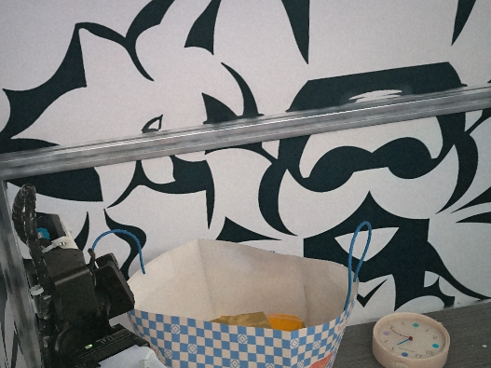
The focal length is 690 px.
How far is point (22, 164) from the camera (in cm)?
99.0
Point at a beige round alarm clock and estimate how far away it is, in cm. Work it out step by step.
Position in the image: (421, 352)
Edge pixels: (372, 344), (449, 344)
Apparent size = 449 - 372 = 77 px
True size ≈ 12.2 cm
Distance from the camera = focal length · true size / apparent size = 690 · 12.2 / 77 = 109.3 cm
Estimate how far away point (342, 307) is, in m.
0.974
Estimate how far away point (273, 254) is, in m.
0.986
